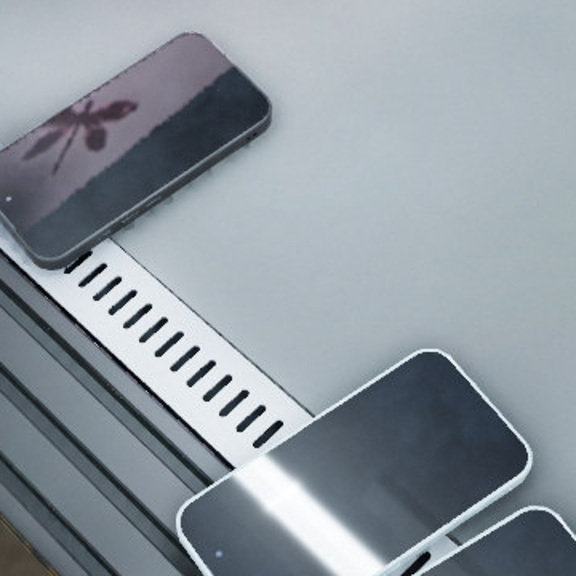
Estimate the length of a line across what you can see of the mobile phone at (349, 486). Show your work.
Real size: about 7.6 cm
Edge pixels: (306, 422), (402, 564)
Apparent size = sqrt((402 - 306)^2 + (564 - 422)^2) = 171 px
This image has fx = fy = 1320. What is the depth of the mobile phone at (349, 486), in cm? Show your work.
Depth = focal length * real size / apparent size = 1320 * 7.6 / 171 = 58.7 cm
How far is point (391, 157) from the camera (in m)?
0.663
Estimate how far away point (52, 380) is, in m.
0.632
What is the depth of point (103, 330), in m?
0.640
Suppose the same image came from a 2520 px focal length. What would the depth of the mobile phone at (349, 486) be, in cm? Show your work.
Depth = focal length * real size / apparent size = 2520 * 7.6 / 171 = 112.0 cm
